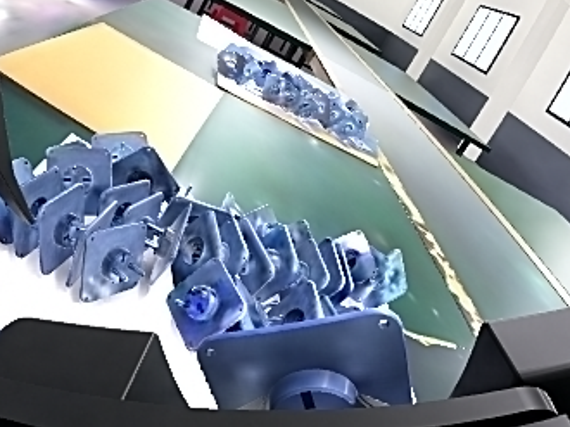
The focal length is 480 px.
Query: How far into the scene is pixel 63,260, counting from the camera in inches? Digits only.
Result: 15.1
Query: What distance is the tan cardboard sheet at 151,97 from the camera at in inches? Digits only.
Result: 29.6
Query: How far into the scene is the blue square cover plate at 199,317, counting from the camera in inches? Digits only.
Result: 15.3
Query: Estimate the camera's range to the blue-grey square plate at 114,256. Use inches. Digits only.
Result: 14.4
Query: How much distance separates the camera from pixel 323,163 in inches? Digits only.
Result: 37.4
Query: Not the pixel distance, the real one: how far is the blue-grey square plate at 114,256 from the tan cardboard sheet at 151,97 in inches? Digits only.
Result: 17.9
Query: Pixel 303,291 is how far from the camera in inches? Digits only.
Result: 17.4
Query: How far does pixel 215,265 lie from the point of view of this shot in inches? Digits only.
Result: 16.3
